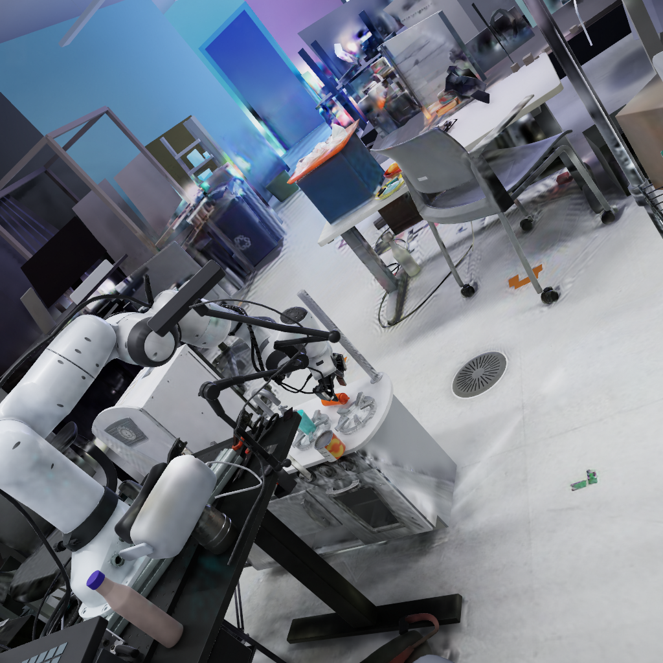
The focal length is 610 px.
farther item, the toy oven door at (355, 503) vs the dark grey cylinder at (214, 533): toy oven door
viewer distance to the drinking bottle at (170, 633) (m): 1.03
distance from camera to the spot at (67, 399) (m): 1.17
farther from viewpoint the blue box at (351, 166) vs the spot at (551, 290): blue box at (351, 166)
the spot at (384, 395) z distance from camera (m): 1.70
closer one (the spot at (191, 597), the spot at (423, 623)): spot at (191, 597)
